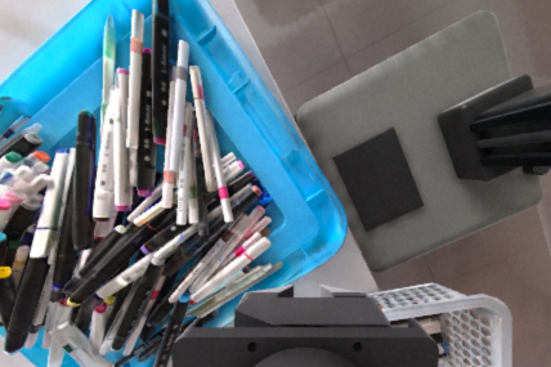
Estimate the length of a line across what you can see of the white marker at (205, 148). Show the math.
Physical size ≈ 10.2 cm
Edge pixels: (198, 97), (212, 191)
Size in pixels = √((212 - 198)² + (191 - 97)²) = 95 px
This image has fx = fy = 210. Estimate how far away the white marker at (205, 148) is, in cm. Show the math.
Distance from the camera = focal length × physical size / size in pixels = 210 × 10.2 / 95 = 22.5 cm
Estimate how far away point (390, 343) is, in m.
0.080
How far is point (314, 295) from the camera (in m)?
0.304
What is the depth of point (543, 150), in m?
0.300
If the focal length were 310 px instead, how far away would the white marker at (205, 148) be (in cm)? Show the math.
Distance from the camera = focal length × physical size / size in pixels = 310 × 10.2 / 95 = 33.3 cm
